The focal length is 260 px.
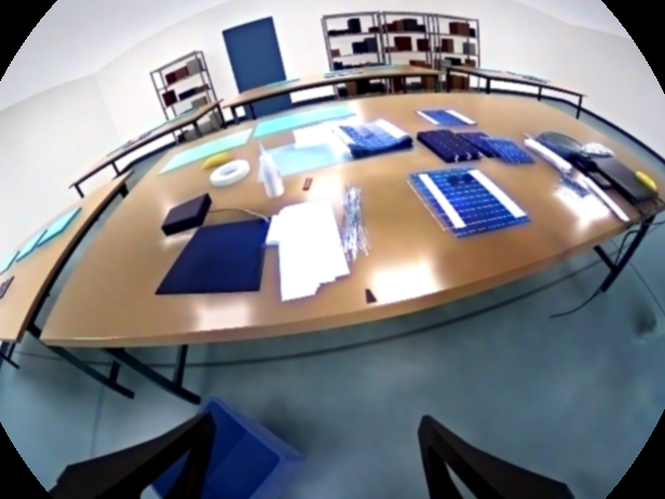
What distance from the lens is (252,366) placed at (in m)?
1.023

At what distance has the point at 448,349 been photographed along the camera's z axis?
37.21 inches

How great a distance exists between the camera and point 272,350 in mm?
1074

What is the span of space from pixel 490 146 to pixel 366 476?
113.0 cm

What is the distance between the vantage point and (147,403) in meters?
0.886

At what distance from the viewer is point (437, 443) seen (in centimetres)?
7.5

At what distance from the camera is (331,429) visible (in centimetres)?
79.2

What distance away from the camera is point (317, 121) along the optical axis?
3.046ft

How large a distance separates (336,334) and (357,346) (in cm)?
11.4

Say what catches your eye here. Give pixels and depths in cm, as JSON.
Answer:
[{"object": "blue solar cell panel", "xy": [470, 198], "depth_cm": 43.6}, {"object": "white strip", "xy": [453, 218], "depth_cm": 39.9}, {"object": "translucent blue sheet", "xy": [302, 150], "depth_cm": 71.5}]

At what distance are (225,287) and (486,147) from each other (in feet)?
2.345

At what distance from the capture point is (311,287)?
1.108 feet

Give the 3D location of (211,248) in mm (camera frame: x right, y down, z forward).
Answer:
(-227, -1, 441)

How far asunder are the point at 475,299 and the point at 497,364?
343mm

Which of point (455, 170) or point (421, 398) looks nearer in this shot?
point (455, 170)

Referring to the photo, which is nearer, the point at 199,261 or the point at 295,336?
the point at 199,261

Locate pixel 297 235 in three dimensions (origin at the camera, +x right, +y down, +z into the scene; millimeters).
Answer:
(-58, -22, 417)

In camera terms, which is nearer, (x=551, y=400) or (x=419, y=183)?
(x=419, y=183)
